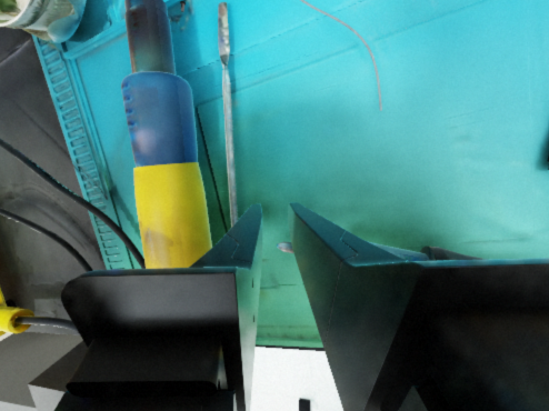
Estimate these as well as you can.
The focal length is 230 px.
Please state the horizontal and vertical adjustment that aligns the gripper's axis with the dark grey cable seen at (23, 319).
[a] right 7.5in and down 4.4in
[b] left 7.5in and down 4.4in
[c] left 7.5in and up 4.4in
[d] right 7.5in and up 4.4in

[b]

Where do I need to move, side to side and up and down, to be pointing at the metal spudger?
[a] left 1.0in and up 3.1in
[b] right 1.0in and up 3.1in
[c] left 1.0in and down 3.1in
[d] right 1.0in and down 3.1in

[a]

left or right to line up w/ point (206, 57)?
[a] right
[b] left

[b]

Along the direction of approach, how far does the metal spudger lie ahead of the tips?
[a] 1.1in
[b] 2.1in

[b]

how much do we shift the wrist sideways to center the fingers on point (342, 43)
[a] right 1.3in
[b] left 1.3in

[a]

Compute the distance along the gripper's forward axis from the finger tips to point (206, 57).
[a] 1.1in
[b] 4.8in
[c] 2.3in
[d] 0.5in

[c]

